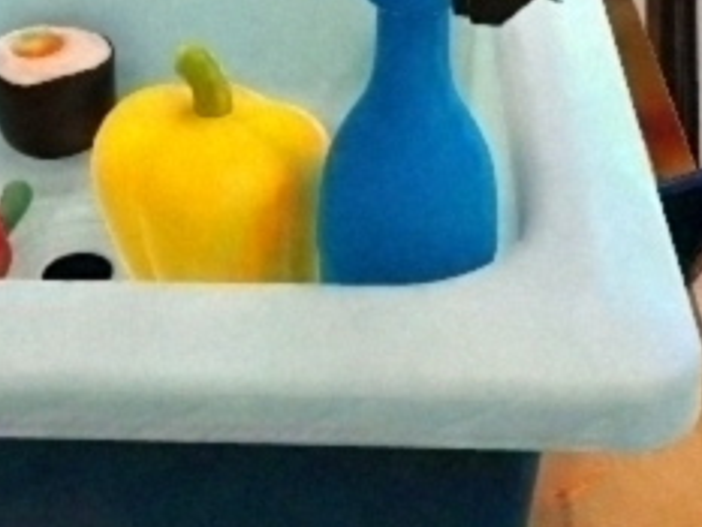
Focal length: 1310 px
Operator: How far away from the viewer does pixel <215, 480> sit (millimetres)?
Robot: 236 millimetres
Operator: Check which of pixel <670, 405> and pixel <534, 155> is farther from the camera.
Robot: pixel <534, 155>
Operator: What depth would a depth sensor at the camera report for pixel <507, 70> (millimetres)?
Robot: 282 millimetres
